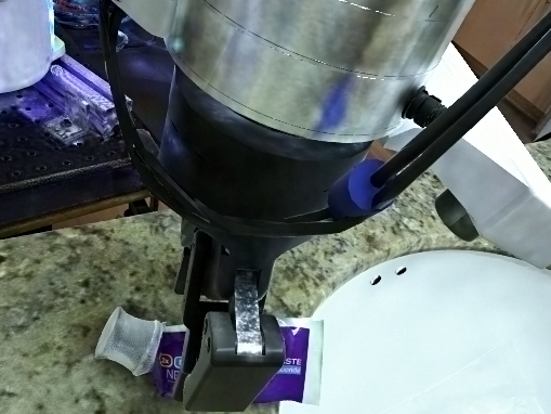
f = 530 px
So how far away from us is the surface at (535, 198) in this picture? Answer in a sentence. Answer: The surface at (535, 198) is at a depth of 15.8 centimetres.
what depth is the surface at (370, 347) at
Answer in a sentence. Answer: The distance between the lens and the surface at (370, 347) is 49.7 centimetres.
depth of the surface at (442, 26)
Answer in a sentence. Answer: The z-distance from the camera to the surface at (442, 26) is 13.8 centimetres.
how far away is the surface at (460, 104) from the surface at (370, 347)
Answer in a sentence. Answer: Between the surface at (370, 347) and the surface at (460, 104), the distance is 41.3 centimetres.
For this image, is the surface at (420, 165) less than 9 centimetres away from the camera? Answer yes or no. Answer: No.
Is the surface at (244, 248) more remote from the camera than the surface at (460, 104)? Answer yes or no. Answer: Yes.
